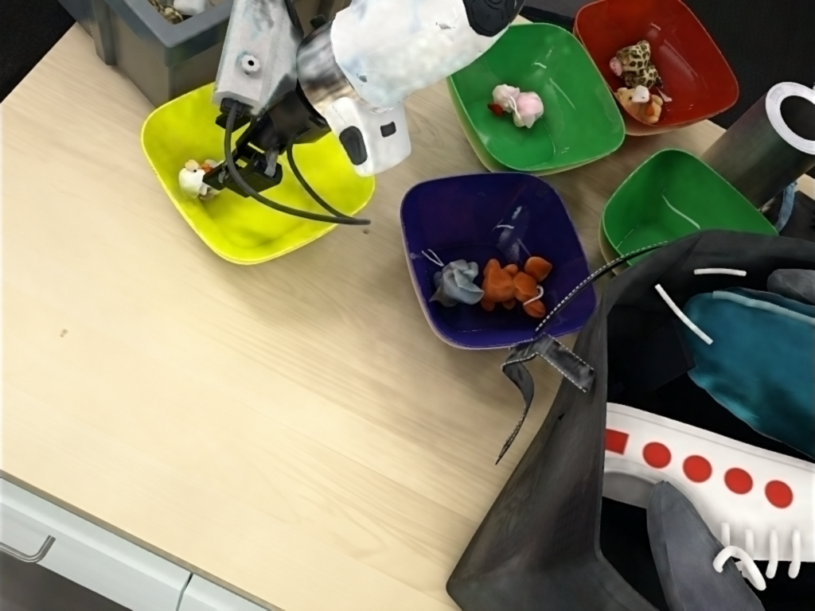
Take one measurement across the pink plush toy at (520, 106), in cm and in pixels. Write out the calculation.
True size ≈ 6.6 cm
Opposite edges: (492, 91), (540, 116)
Size in the image = √((540 - 492)² + (116 - 91)²) = 54 px
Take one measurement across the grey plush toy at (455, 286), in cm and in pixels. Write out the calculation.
True size ≈ 4.8 cm
Opposite edges: (453, 261), (457, 303)
Size in the image = √((457 - 453)² + (303 - 261)²) = 42 px
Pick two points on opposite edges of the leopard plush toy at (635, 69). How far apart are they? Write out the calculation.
True size ≈ 5.0 cm
Opposite edges: (618, 75), (652, 64)
Size in the image = √((652 - 618)² + (75 - 64)²) = 36 px
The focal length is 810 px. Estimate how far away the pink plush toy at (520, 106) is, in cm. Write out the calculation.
Depth = focal length × true size / size in the image = 810 × 6.6 / 54 = 99.0 cm
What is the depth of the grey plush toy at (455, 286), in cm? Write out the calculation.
Depth = focal length × true size / size in the image = 810 × 4.8 / 42 = 92.6 cm
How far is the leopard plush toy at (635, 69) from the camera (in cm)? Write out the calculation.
Depth = focal length × true size / size in the image = 810 × 5.0 / 36 = 112.5 cm
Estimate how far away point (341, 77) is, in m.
0.650
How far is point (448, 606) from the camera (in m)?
0.765
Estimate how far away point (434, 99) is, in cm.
100.6
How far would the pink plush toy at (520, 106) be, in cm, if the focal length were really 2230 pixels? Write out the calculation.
Depth = focal length × true size / size in the image = 2230 × 6.6 / 54 = 272.6 cm
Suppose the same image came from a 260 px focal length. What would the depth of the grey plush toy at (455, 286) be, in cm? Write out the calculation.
Depth = focal length × true size / size in the image = 260 × 4.8 / 42 = 29.7 cm
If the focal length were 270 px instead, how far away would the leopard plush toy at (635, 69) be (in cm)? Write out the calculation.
Depth = focal length × true size / size in the image = 270 × 5.0 / 36 = 37.5 cm
